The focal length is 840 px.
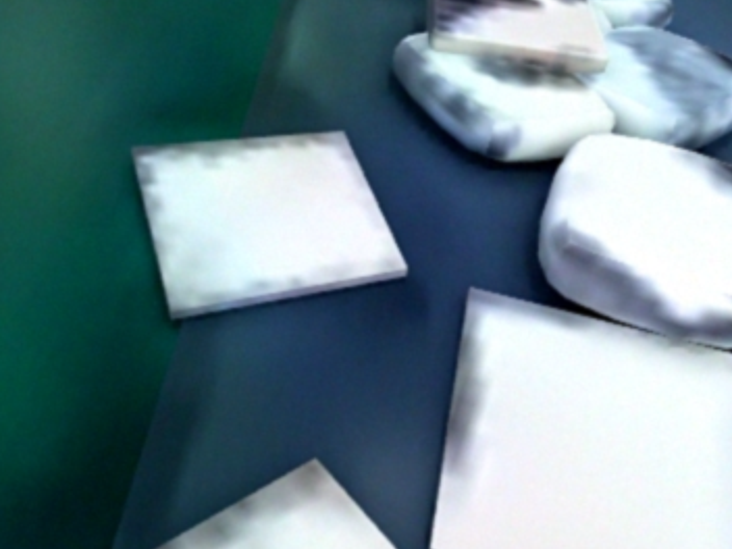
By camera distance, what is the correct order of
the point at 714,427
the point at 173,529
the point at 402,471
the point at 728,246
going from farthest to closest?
the point at 728,246 > the point at 714,427 > the point at 402,471 > the point at 173,529

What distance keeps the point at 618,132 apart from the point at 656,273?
0.330 feet

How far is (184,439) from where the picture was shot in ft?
0.617

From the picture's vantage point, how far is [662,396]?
0.720ft

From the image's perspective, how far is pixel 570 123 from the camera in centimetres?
30.2

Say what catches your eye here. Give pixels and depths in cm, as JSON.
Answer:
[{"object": "flat white square", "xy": [277, 227], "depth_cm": 25.1}]

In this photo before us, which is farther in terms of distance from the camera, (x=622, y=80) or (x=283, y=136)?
(x=622, y=80)

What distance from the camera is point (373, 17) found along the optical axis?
0.396m

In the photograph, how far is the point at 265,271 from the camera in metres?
0.234

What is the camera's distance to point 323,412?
0.660 feet

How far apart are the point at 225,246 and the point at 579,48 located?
0.169 meters

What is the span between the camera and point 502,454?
0.195m

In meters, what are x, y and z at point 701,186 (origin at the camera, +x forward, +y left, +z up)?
(0.272, -0.104, 0.027)

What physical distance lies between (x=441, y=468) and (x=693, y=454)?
0.063m

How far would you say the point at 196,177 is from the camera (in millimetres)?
266

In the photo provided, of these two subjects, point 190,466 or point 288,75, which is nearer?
point 190,466

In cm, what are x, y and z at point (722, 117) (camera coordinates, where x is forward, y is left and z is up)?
(32.6, -13.2, 5.8)

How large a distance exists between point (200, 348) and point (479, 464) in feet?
0.247
